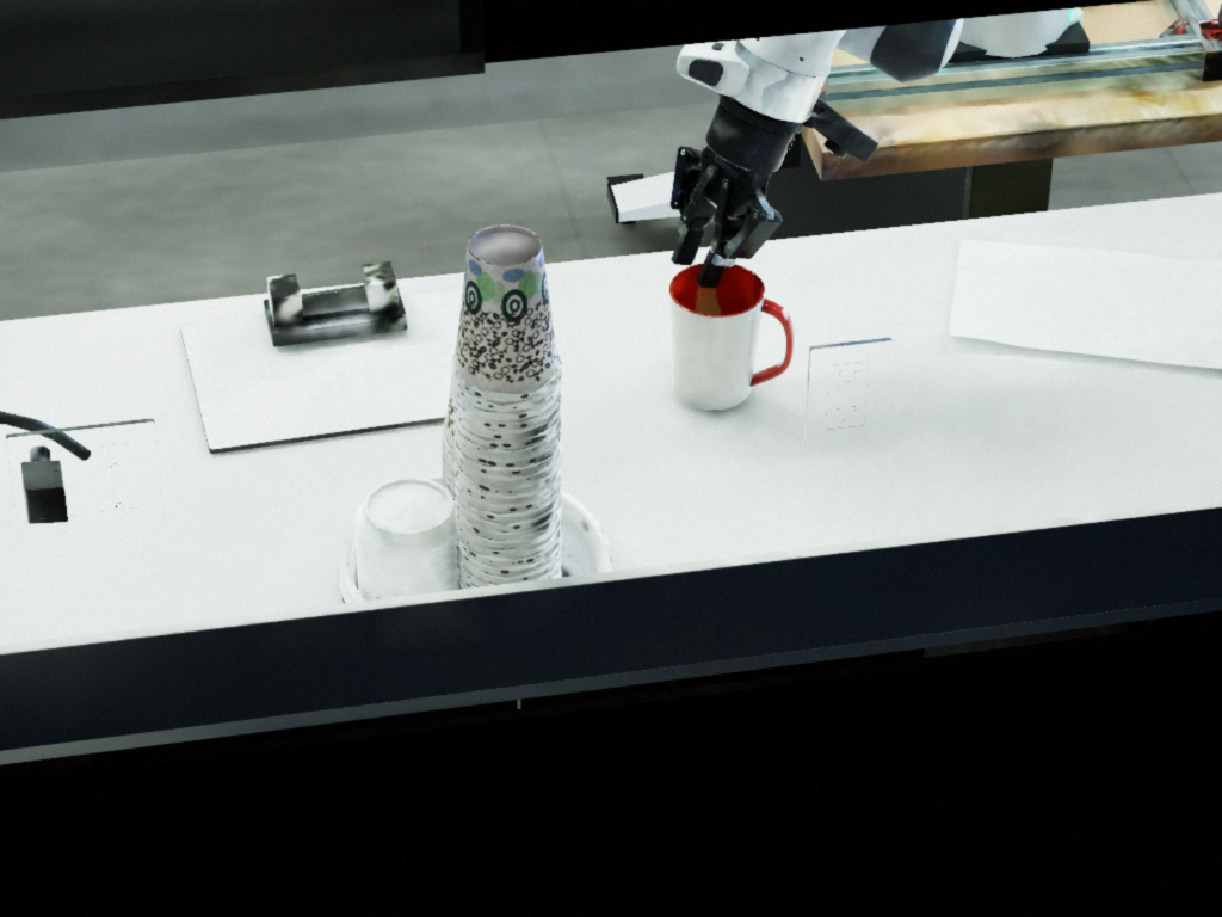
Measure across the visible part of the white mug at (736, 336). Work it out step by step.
Real size ≈ 11.4 cm
Edges: (670, 336), (794, 336)
Size in pixels = 794 − 670 = 124 px
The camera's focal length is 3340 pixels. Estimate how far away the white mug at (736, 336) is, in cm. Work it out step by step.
Depth = focal length × real size ÷ size in pixels = 3340 × 11.4 ÷ 124 = 307.1 cm
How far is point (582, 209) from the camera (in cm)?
492.1
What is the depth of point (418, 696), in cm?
280.3
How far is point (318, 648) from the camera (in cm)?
274.9
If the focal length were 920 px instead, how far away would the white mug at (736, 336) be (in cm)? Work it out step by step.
Depth = focal length × real size ÷ size in pixels = 920 × 11.4 ÷ 124 = 84.6 cm
